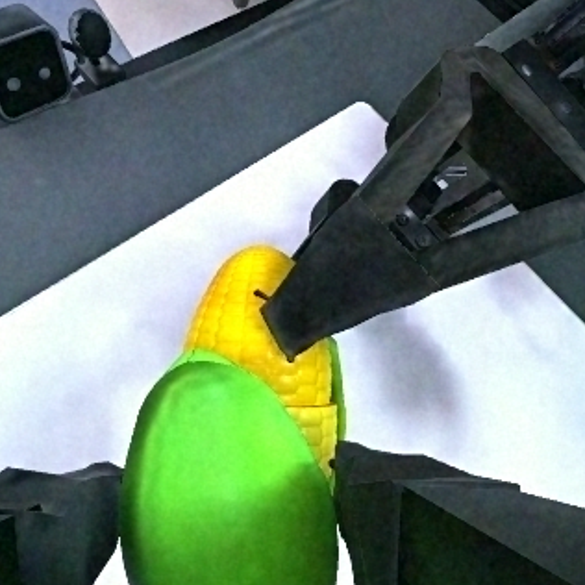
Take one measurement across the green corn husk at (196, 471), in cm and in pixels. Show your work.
Actual size ≈ 3.1 cm
Edge pixels: (124, 471), (323, 471)
Size in pixels = 323 − 124 = 199 px
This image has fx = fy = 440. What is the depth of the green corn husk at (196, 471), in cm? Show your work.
Depth = focal length × actual size / size in pixels = 440 × 3.1 / 199 = 6.9 cm
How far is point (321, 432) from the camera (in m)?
0.09
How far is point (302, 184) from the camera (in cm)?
26.9
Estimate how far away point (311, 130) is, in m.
0.29
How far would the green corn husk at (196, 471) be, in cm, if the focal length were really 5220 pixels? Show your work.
Depth = focal length × actual size / size in pixels = 5220 × 3.1 / 199 = 81.3 cm
